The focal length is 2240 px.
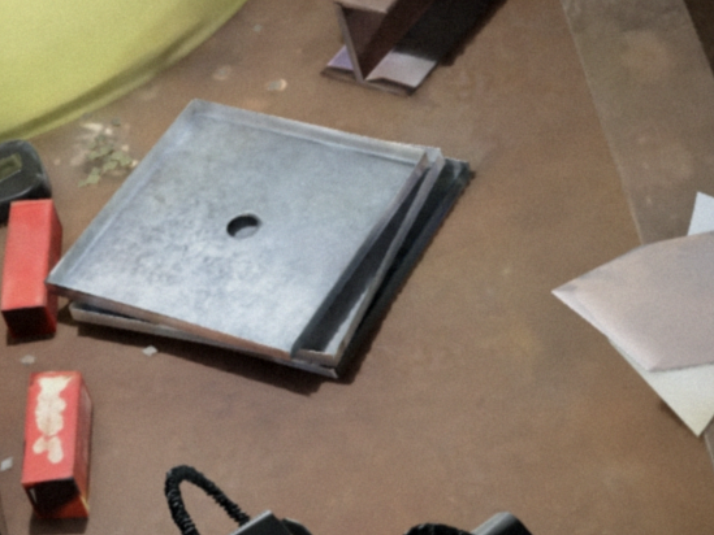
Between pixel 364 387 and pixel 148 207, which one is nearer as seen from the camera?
pixel 364 387

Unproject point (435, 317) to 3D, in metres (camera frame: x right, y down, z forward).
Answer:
(0.060, 0.039, 1.730)

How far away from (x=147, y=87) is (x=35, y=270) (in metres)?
0.270

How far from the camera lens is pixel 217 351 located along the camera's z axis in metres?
1.749

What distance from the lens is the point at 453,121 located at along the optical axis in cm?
189.1

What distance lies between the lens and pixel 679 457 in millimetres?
1586

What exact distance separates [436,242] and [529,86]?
0.195 metres

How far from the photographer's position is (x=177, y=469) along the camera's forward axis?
1347 mm

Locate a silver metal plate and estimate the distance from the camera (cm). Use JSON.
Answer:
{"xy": [341, 211], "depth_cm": 179.3}

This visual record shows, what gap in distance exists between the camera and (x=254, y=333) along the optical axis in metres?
1.713

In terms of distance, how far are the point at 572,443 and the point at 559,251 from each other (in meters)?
0.199

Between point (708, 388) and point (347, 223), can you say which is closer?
point (708, 388)

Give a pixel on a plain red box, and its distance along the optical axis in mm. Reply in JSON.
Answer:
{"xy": [35, 222], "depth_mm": 1843}

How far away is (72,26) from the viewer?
1.933 metres

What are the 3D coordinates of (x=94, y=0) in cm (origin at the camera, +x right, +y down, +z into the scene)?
(-22.7, -23.1, 193.1)

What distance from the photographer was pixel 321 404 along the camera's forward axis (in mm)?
1687

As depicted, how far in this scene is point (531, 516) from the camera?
1.573 m

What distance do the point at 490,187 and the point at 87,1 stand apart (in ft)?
1.291

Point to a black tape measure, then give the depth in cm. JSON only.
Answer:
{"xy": [20, 181], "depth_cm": 189.9}

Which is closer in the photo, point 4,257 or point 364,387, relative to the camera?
point 364,387

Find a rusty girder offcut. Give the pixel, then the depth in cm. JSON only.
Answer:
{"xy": [388, 55], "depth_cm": 195.5}
